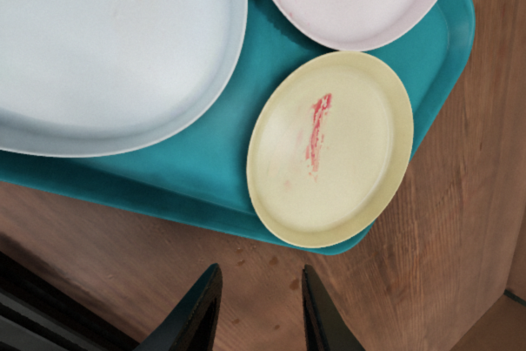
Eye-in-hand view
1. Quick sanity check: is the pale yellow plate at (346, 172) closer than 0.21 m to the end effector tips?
yes
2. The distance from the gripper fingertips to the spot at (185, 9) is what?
0.161 m, roughly.
